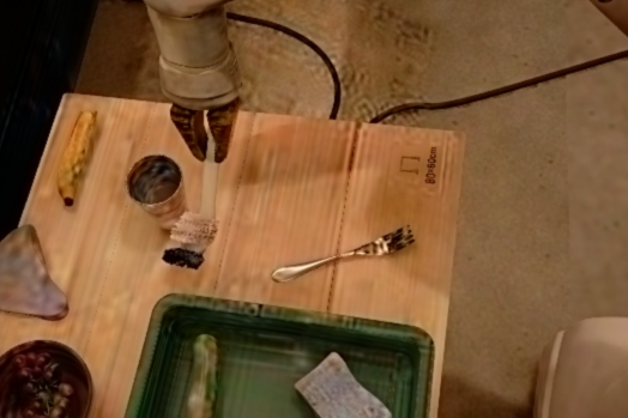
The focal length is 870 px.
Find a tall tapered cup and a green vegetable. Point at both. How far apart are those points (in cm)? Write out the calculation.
Tall tapered cup: at (150, 173), depth ≈ 114.4 cm
Green vegetable: at (206, 383), depth ≈ 104.3 cm
Offset in the image plane ≈ 26.7 cm
Depth offset = 114.4 − 104.3 = 10.1 cm
Total distance = √(offset in the image plane² + depth offset²) = √(26.7² + 10.1²) = 28.5 cm
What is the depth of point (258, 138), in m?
1.234
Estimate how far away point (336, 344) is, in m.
1.071
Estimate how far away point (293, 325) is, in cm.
104.2
